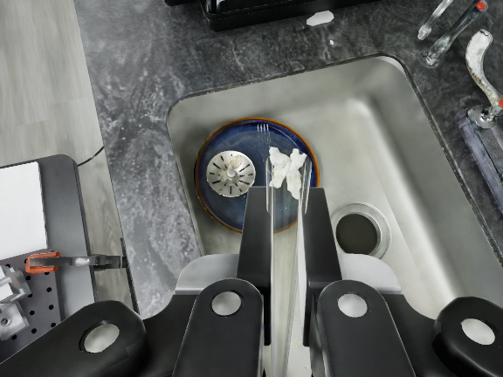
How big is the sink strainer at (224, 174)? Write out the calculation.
True size ≈ 8.3 cm
Edge pixels: (206, 174), (255, 174)
Size in the image = 255 - 206 = 49 px
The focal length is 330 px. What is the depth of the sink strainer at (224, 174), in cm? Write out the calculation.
Distance = focal length · true size / size in the image = 330 · 8.3 / 49 = 55.9 cm
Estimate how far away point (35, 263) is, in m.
0.472
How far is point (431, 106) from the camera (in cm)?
52.2
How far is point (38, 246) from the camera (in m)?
0.507
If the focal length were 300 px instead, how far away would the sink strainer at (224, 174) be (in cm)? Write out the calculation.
Distance = focal length · true size / size in the image = 300 · 8.3 / 49 = 50.8 cm
